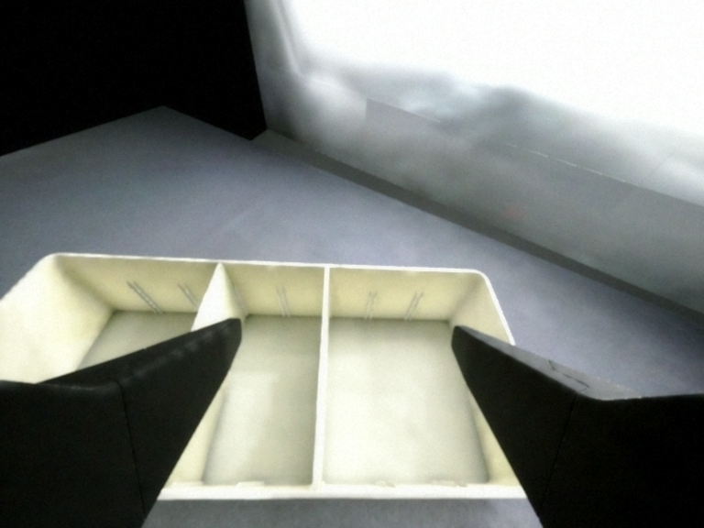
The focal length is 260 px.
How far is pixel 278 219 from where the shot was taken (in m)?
0.30

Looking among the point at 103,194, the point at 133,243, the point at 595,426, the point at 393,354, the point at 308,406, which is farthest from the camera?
the point at 103,194

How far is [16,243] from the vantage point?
254mm

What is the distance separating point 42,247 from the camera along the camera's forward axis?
25.4 centimetres

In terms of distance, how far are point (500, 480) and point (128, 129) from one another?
61.2 centimetres

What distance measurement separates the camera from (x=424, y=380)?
196 millimetres

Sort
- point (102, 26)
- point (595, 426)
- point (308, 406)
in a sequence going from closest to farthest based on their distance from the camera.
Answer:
point (595, 426) → point (308, 406) → point (102, 26)

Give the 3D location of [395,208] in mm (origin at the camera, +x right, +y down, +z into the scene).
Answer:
(55, -70, 330)

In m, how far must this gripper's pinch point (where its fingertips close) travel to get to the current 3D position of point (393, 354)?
0.12

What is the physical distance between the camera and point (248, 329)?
212 mm

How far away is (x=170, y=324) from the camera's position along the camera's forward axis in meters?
0.21

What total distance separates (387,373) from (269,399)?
86 mm

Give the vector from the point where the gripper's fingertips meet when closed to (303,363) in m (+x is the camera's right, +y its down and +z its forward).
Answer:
(-0.035, 0.047, 0.091)

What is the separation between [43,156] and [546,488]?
57.9cm

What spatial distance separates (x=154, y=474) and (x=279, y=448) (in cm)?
12.1

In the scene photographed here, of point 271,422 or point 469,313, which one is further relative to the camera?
point 469,313

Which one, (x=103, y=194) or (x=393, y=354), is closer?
(x=393, y=354)

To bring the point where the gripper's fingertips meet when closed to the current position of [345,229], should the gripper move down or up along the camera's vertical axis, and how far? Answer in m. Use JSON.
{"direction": "up", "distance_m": 0.068}

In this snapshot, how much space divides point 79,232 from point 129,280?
0.511 ft

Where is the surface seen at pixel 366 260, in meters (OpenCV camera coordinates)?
(0.015, -0.003, 0.271)

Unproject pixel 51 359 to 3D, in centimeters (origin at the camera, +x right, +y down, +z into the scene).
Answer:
(-19.5, 6.2, 16.8)

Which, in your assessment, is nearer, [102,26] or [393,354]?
[393,354]

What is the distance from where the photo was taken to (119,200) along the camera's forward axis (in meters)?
0.30

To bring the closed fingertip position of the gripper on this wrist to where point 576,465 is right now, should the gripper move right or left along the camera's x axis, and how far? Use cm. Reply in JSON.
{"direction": "right", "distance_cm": 5.0}

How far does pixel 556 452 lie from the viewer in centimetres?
6.1

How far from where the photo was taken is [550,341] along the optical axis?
227mm

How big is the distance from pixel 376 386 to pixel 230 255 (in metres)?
0.19
